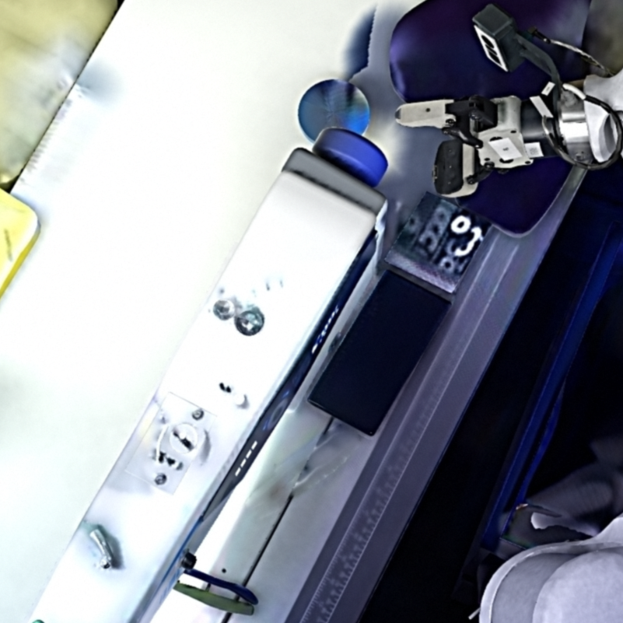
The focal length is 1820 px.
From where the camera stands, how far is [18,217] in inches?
73.33

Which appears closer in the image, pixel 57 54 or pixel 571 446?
pixel 57 54

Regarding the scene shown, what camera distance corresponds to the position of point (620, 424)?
7.077 ft

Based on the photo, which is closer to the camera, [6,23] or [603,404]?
[6,23]

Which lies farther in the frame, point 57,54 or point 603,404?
point 603,404

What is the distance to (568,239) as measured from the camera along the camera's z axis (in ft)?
8.49

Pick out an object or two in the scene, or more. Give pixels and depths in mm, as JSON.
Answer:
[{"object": "black rectangular slab", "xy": [386, 323], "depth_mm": 1872}, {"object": "dark square tile", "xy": [445, 245], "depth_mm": 1897}]

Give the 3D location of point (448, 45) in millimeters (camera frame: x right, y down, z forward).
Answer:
(143, -278, 1904)

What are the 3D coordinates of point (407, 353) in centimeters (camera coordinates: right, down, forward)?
(9.8, 4.3, 186.4)

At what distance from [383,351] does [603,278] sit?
316 mm

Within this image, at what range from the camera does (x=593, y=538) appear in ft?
5.04

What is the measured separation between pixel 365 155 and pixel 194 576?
0.45 meters

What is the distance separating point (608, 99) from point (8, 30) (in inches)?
26.27

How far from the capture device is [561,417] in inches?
84.77

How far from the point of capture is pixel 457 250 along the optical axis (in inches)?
74.63

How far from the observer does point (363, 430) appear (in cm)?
184.6

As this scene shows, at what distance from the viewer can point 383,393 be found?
1.85 metres

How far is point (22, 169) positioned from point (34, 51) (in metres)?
0.13
